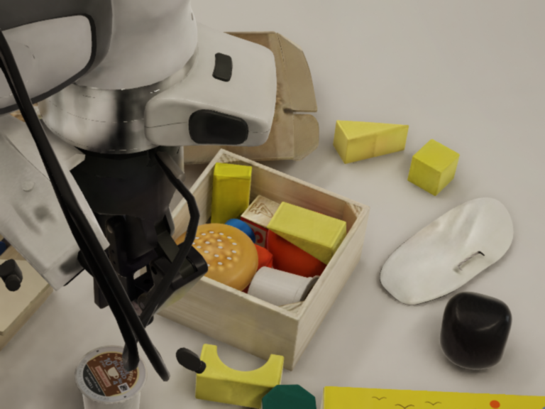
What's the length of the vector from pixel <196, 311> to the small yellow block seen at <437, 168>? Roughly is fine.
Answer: 25 centimeters
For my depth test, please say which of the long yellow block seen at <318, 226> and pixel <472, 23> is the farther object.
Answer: pixel <472, 23>
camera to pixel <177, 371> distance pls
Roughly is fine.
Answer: 101 centimeters
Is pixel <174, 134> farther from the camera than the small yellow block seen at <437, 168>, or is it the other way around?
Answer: the small yellow block seen at <437, 168>
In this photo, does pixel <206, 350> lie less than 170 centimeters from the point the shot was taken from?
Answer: yes
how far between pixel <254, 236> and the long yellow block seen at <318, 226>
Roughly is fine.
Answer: 6 centimeters
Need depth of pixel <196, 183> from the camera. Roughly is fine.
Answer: 106 centimeters
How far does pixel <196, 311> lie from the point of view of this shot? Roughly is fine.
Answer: 102 centimeters
